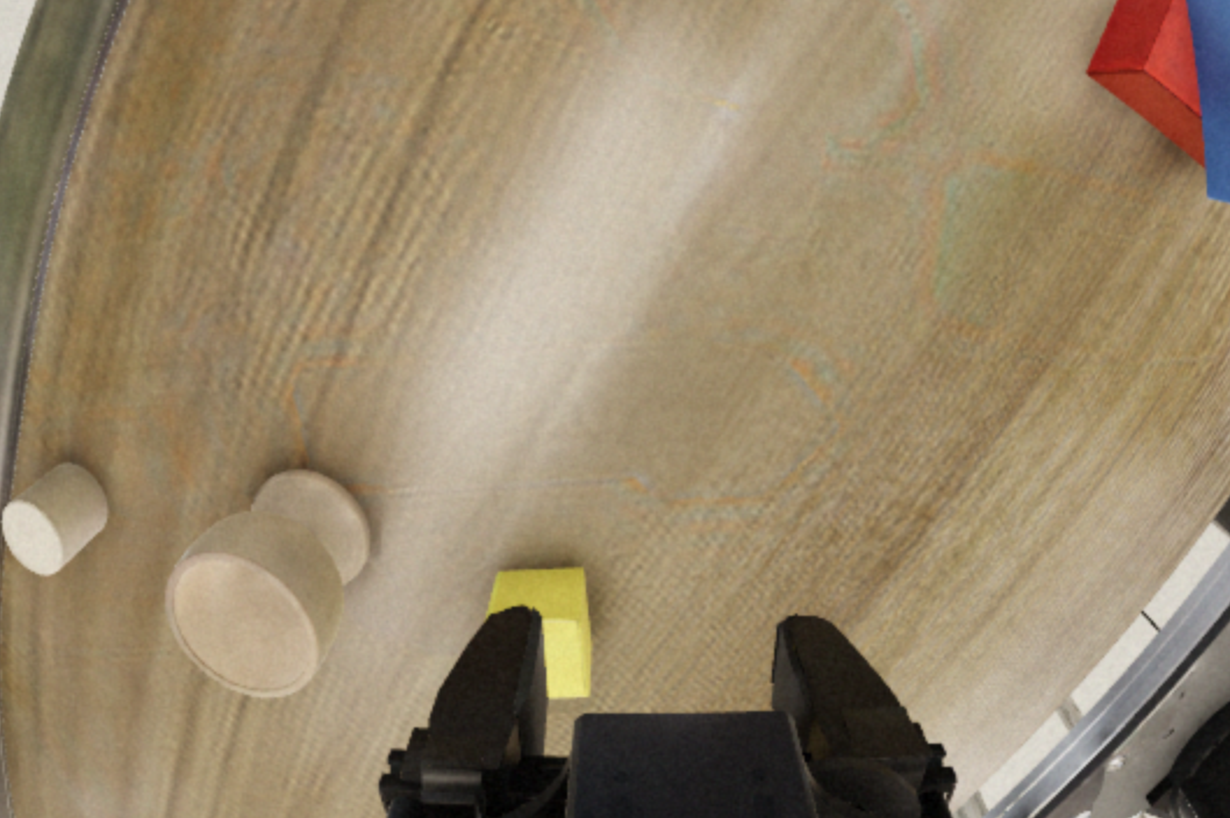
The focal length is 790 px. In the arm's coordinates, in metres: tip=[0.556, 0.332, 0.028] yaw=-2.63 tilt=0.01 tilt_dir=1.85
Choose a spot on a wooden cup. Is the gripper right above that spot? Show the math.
Wooden cup: pixel (270, 642)
Going straight down, the gripper lands at: (652, 500)
Error right in the picture ≈ -0.113 m
Error up in the picture ≈ -0.028 m
Picture right, in the arm's axes = (cos(yaw), sin(yaw)) = (cos(-2.63), sin(-2.63)) = (-0.872, -0.490)
Picture up, in the arm's axes = (-sin(yaw), cos(yaw)) = (0.490, -0.872)
Move = error right × picture right + error up × picture up = -0.113 × (-0.872, -0.490) + (-0.028) × (0.490, -0.872) = (0.085, 0.080) m
Target = tip + move = (0.556, 0.332) + (0.085, 0.080) = (0.641, 0.412) m
Distance to move = √(0.085² + 0.080²) = 0.117 m
Lined up (within 0.02 m)? 0.117 ≥ 0.02, so no
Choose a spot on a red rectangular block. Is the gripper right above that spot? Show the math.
Red rectangular block: pixel (1135, 33)
Going straight down, the gripper lands at: (652, 500)
Error right in the picture ≈ 0.129 m
Error up in the picture ≈ 0.149 m
Picture right, in the arm's axes = (cos(yaw), sin(yaw)) = (cos(-2.63), sin(-2.63)) = (-0.872, -0.490)
Picture up, in the arm's axes = (-sin(yaw), cos(yaw)) = (0.490, -0.872)
Move = error right × picture right + error up × picture up = 0.129 × (-0.872, -0.490) + 0.149 × (0.490, -0.872) = (-0.039, -0.193) m
Target = tip + move = (0.556, 0.332) + (-0.039, -0.193) = (0.517, 0.139) m
Distance to move = √((-0.039)² + (-0.193)²) = 0.197 m
Lined up (within 0.02 m)? 0.197 ≥ 0.02, so no
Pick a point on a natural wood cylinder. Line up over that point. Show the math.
Natural wood cylinder: pixel (82, 503)
Going straight down, the gripper lands at: (652, 500)
Error right in the picture ≈ -0.194 m
Error up in the picture ≈ 0.003 m
Picture right, in the arm's axes = (cos(yaw), sin(yaw)) = (cos(-2.63), sin(-2.63)) = (-0.872, -0.490)
Picture up, in the arm's axes = (-sin(yaw), cos(yaw)) = (0.490, -0.872)
Move = error right × picture right + error up × picture up = -0.194 × (-0.872, -0.490) + 0.003 × (0.490, -0.872) = (0.171, 0.092) m
Target = tip + move = (0.556, 0.332) + (0.171, 0.092) = (0.727, 0.424) m
Distance to move = √(0.171² + 0.092²) = 0.194 m
Lined up already (within 0.02 m)? 0.194 ≥ 0.02, so no
